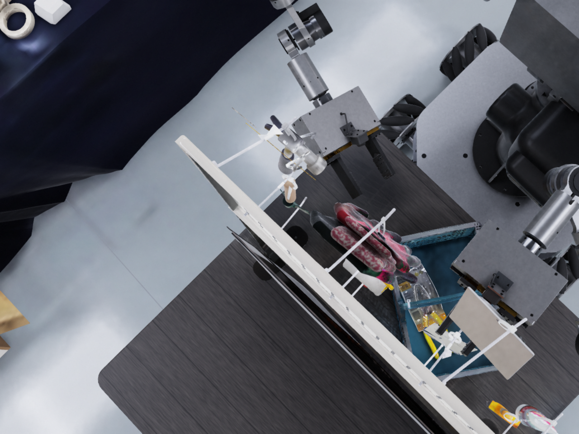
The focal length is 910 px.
Tell me whether the spot at (16, 372) is closer to the camera than the small white block seen at (52, 12). no
Tell me whether the spot at (539, 104) is closer to the camera than the spot at (101, 362). yes
Tell me whether the spot at (93, 212) is closer to the camera than the spot at (192, 422). no
